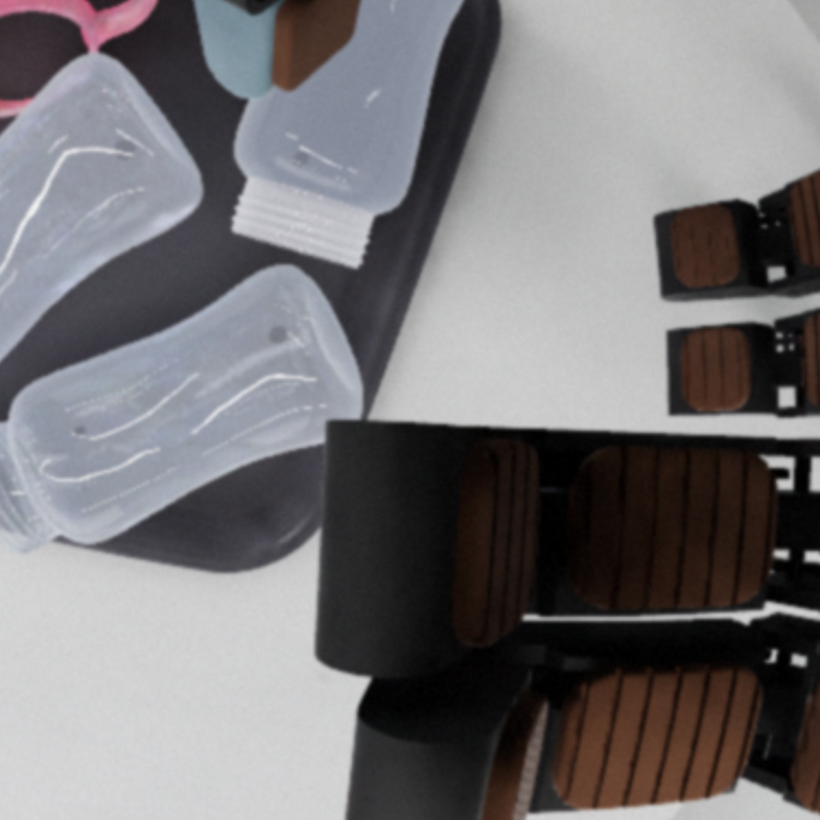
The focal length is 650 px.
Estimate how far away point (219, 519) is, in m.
0.298
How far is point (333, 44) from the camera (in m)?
0.092
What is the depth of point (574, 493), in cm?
6.5
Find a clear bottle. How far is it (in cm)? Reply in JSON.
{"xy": [165, 390], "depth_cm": 21.4}
